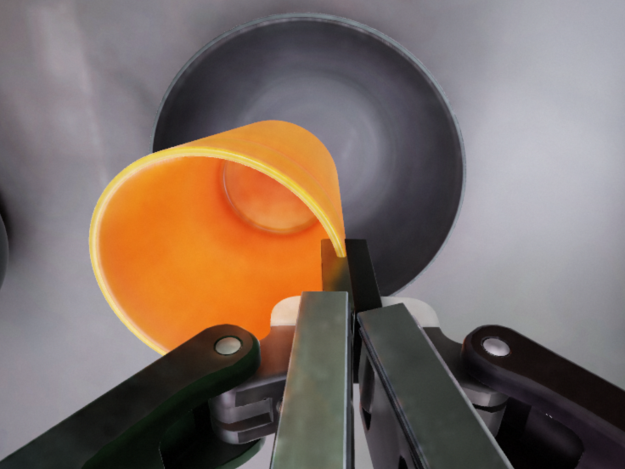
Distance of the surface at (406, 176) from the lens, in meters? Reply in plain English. Seen from the camera, the surface at (406, 176) lies at a depth of 0.288 meters.
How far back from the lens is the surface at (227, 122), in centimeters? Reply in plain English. Seen from the camera, the surface at (227, 122) lies at a depth of 28.5 centimeters.
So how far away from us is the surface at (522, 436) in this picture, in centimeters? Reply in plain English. The surface at (522, 436) lies at roughly 9.3 centimeters from the camera.
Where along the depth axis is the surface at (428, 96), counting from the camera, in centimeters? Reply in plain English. The range from the camera to the surface at (428, 96) is 23.5 centimeters.
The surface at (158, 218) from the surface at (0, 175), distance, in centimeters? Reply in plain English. The segment joining the surface at (158, 218) and the surface at (0, 175) has a length of 24.4 centimeters.
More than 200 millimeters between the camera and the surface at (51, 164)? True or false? True.
